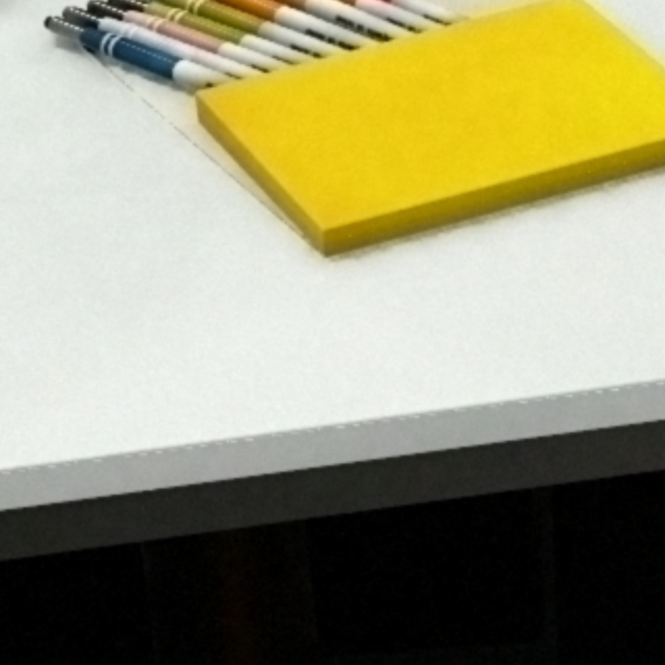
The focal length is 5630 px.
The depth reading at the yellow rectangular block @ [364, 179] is 1.5 m.
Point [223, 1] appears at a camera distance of 1.7 m.
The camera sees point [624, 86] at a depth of 1.6 m.
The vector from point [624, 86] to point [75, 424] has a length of 0.2 m.
